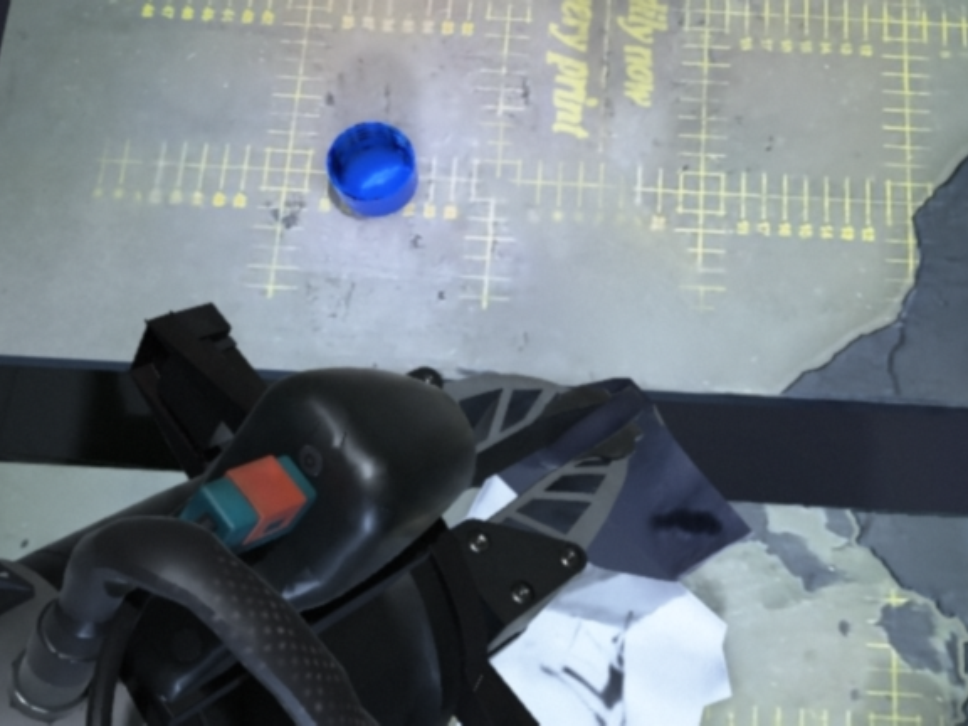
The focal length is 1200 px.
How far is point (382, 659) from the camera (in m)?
0.228
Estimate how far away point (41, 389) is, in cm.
128.8
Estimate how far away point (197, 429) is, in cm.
27.5
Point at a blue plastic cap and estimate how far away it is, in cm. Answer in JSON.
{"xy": [377, 185], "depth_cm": 57.4}
